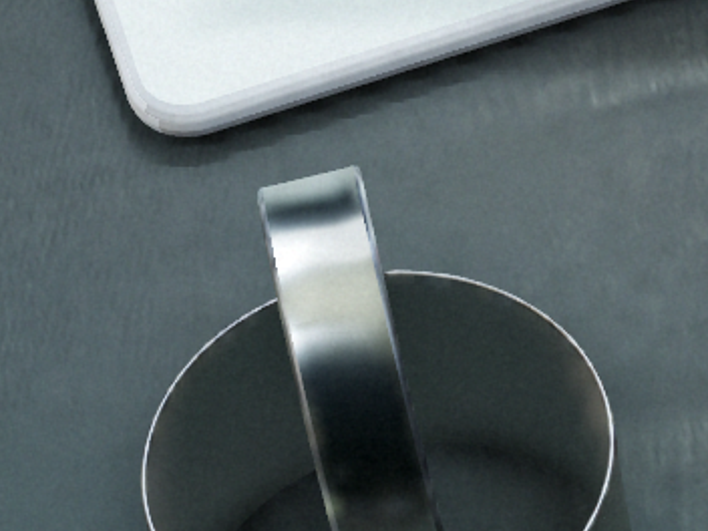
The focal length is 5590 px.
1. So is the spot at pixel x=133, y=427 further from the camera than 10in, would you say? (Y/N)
Y.
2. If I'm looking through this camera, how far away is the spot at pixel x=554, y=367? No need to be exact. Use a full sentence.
The depth of the spot at pixel x=554, y=367 is 26in.
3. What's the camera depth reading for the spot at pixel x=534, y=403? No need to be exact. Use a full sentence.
Judging by eye, the spot at pixel x=534, y=403 is 27in from the camera.
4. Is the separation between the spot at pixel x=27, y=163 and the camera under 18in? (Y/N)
N.
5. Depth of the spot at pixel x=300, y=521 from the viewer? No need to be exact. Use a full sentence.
In camera coordinates, the spot at pixel x=300, y=521 has a depth of 27in.
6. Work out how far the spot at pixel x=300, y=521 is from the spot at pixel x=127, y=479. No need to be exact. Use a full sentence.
In the real scene, the spot at pixel x=300, y=521 and the spot at pixel x=127, y=479 are separated by 1in, point to point.
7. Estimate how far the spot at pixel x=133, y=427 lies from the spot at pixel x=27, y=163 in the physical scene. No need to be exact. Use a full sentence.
The distance from the spot at pixel x=27, y=163 to the spot at pixel x=133, y=427 is 2in.
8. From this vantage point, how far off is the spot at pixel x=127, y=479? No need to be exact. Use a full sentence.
In this image, the depth of the spot at pixel x=127, y=479 is roughly 28in.
